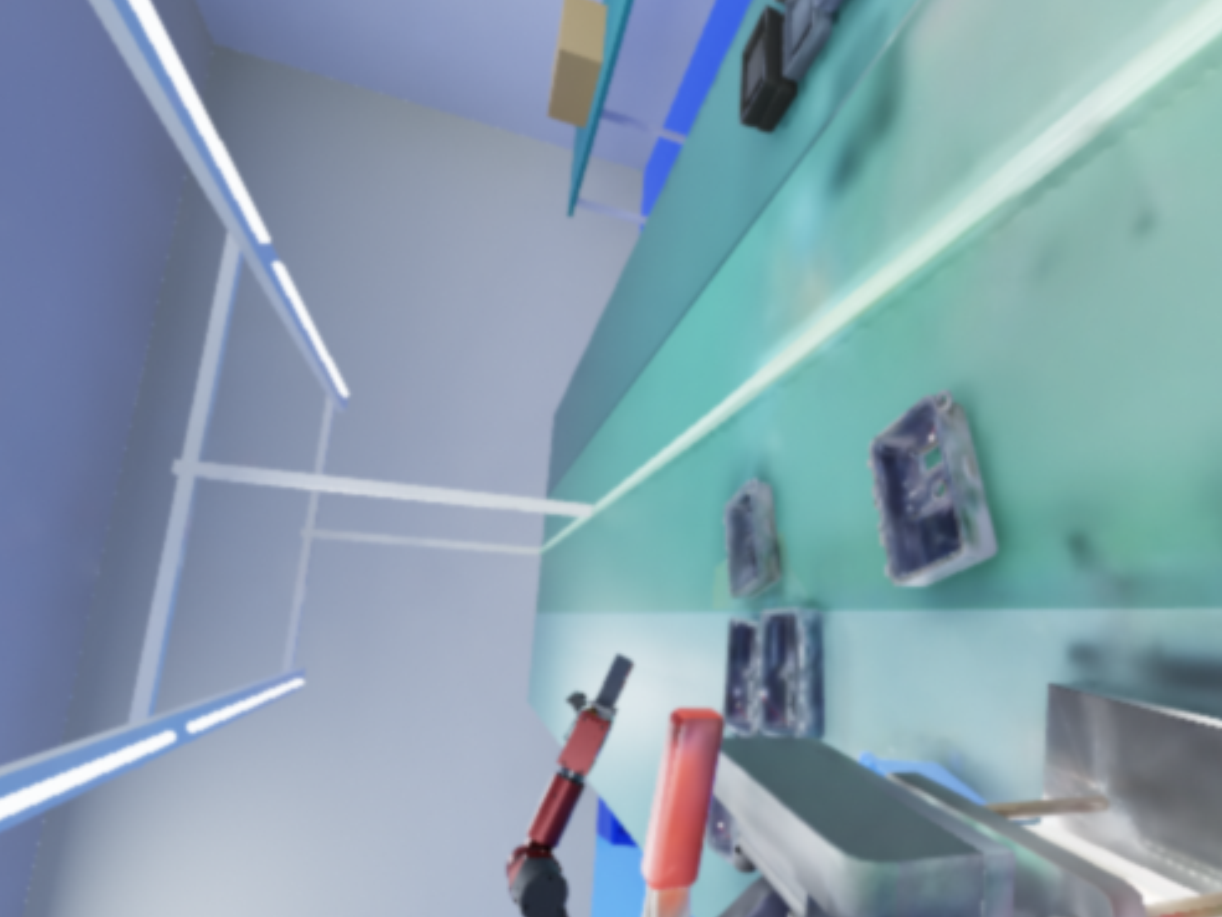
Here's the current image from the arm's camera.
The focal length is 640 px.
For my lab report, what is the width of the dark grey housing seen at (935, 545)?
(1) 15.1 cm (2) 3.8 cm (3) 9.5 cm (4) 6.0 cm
(3)
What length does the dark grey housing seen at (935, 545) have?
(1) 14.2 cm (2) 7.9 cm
(1)
